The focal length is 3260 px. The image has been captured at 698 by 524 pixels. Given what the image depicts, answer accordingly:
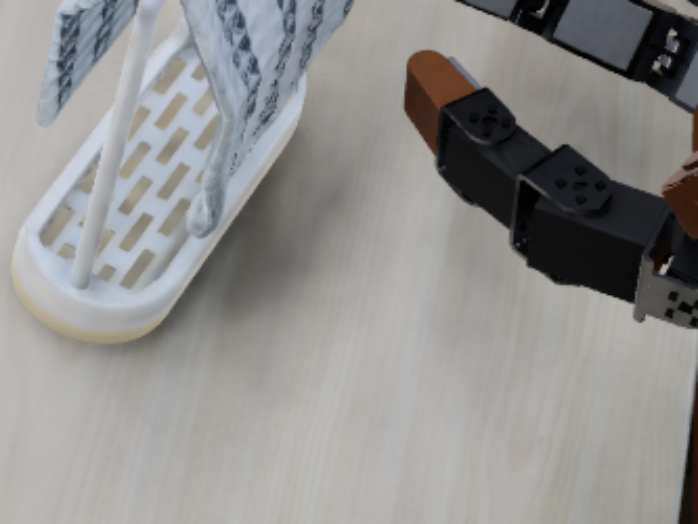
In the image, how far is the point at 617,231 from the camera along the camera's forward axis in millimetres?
1171

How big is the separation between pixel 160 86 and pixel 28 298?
0.13 metres

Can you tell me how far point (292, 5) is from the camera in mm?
1185

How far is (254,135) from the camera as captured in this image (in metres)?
1.23

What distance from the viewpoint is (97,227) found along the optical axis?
3.949ft

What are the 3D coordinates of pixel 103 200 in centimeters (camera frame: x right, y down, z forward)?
(-9.0, -2.3, 119.2)

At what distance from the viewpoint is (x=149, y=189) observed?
1.29 meters

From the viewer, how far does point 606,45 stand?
1.30m

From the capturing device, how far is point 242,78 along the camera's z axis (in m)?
1.16

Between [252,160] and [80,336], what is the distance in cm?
10.4

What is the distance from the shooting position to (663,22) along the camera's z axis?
1307 millimetres

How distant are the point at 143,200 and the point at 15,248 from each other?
58mm

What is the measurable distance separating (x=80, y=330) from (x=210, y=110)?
126 mm

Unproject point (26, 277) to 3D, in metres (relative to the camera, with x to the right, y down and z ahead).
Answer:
(-0.123, 0.006, 1.243)

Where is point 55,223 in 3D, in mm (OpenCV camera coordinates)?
(-115, -15, 1279)

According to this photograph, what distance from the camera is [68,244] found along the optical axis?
126.2 cm
